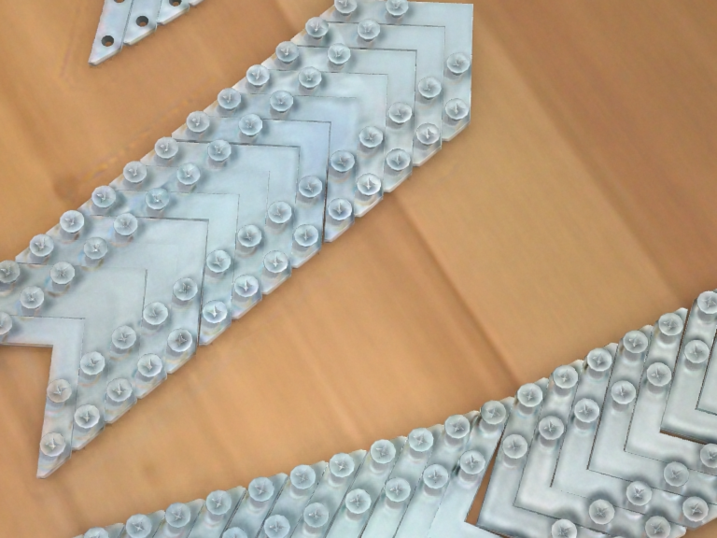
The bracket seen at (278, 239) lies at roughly forty-seven centimetres from the camera.
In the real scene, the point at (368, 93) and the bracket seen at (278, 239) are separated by five centimetres, point to point.
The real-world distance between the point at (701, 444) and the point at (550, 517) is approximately four centimetres.
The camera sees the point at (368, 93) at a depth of forty-nine centimetres.
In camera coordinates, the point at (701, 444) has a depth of forty-five centimetres.
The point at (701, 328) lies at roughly forty-six centimetres from the camera.
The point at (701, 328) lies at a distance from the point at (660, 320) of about one centimetre.
